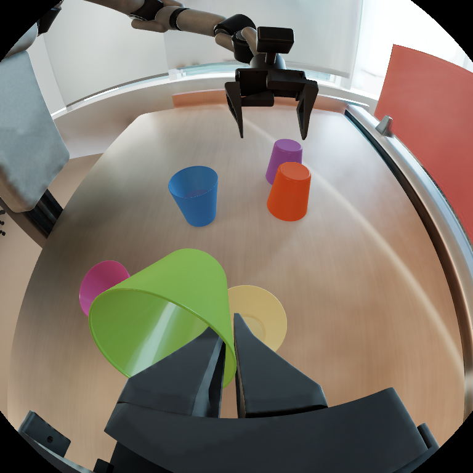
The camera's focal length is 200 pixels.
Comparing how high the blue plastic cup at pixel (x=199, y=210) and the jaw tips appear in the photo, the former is higher.
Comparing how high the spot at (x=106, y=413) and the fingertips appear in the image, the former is lower.
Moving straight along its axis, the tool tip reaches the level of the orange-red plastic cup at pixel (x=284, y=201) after 23.4 cm.
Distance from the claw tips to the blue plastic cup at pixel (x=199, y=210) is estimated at 21.9 cm.
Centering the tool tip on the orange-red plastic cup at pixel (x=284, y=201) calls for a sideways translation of 8.3 cm right.
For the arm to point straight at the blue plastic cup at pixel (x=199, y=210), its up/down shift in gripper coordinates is 3.2 cm up.
